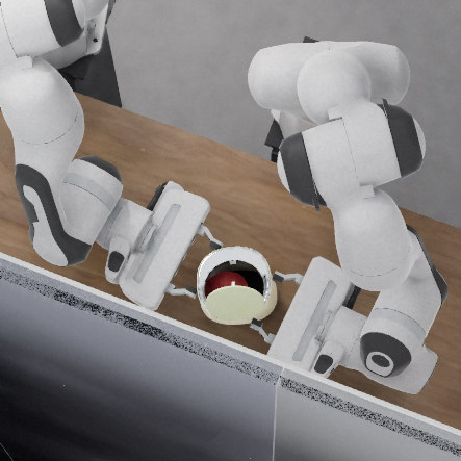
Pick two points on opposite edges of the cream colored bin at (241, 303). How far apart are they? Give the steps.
Physical span ≈ 12.7 cm
Edge pixels: (236, 246), (236, 324)
Span in pixels = 324 − 246 = 78 px
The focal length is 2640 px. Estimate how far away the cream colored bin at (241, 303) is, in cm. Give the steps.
Depth = focal length × physical span ÷ span in pixels = 2640 × 12.7 ÷ 78 = 429.8 cm
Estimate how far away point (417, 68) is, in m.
5.264
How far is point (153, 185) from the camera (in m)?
4.424
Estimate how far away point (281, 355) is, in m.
4.231
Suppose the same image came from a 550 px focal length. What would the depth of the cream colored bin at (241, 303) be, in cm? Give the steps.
Depth = focal length × physical span ÷ span in pixels = 550 × 12.7 ÷ 78 = 89.6 cm
